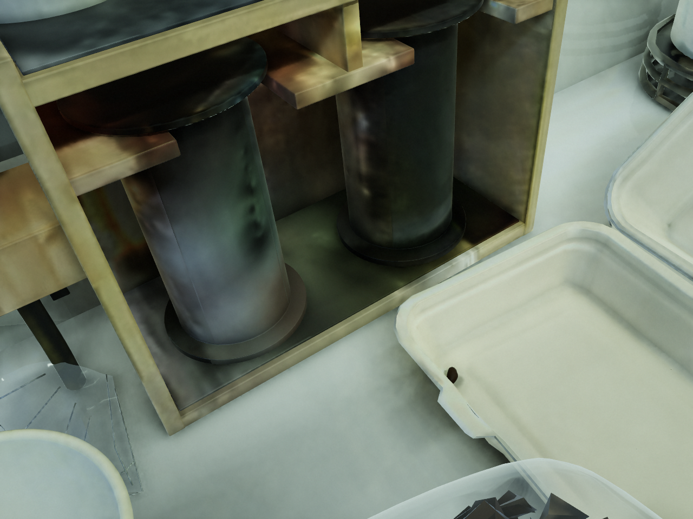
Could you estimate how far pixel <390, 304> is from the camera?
approx. 361 mm
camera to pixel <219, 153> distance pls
approx. 262 mm
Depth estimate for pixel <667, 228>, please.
approx. 383 mm
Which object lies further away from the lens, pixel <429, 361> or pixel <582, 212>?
pixel <582, 212>
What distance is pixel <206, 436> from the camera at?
approx. 313 mm
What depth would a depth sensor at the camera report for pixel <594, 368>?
approx. 320 mm
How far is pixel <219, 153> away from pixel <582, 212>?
approx. 266 mm
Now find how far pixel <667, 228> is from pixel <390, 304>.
approx. 181 mm
